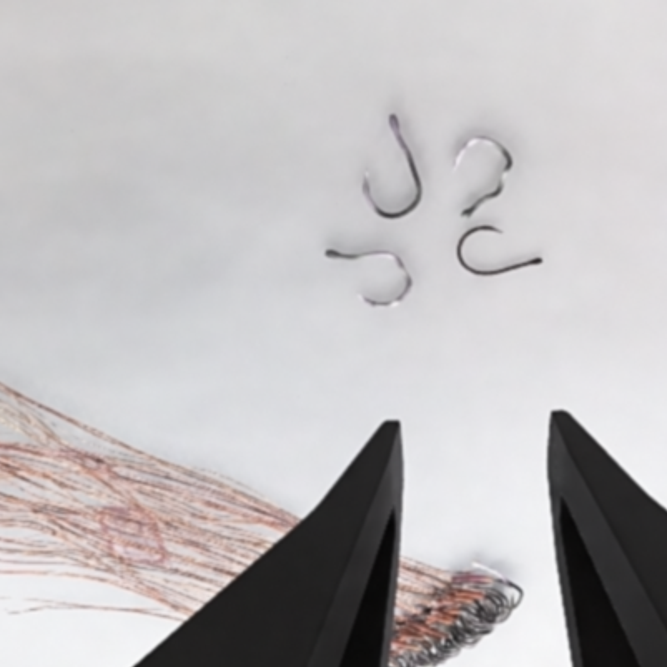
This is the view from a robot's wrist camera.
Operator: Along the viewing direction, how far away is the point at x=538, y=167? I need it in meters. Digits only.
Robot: 0.182
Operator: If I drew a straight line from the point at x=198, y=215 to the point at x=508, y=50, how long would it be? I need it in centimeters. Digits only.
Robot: 11.4
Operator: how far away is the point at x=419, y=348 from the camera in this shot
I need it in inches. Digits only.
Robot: 9.0
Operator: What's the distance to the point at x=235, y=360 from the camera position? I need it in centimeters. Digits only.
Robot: 24.7
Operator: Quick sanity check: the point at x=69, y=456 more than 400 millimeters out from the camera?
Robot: no
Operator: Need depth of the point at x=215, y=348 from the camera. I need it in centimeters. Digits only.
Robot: 24.5
